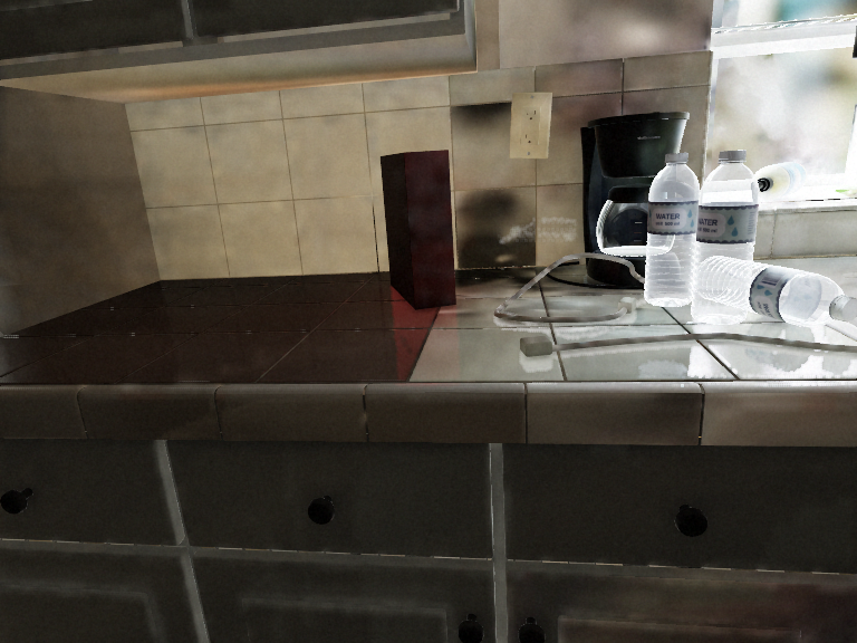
Q1. Report the depth value at the power cord at (541, 348). [cm] Just the number.
A1. 58.0

Q2. Compare the dark red box with the water bottle at (714, 280): which one is closer to the camera?
A2. water bottle

Q3. Taking depth into account, what's the distance between the dark red box at (404, 173) and the water bottle at (714, 280) (cm)? Just the number.
A3. 41.5

Q4. How long is the water bottle at (714, 280) physically (cm)? Just the number.
A4. 18.6

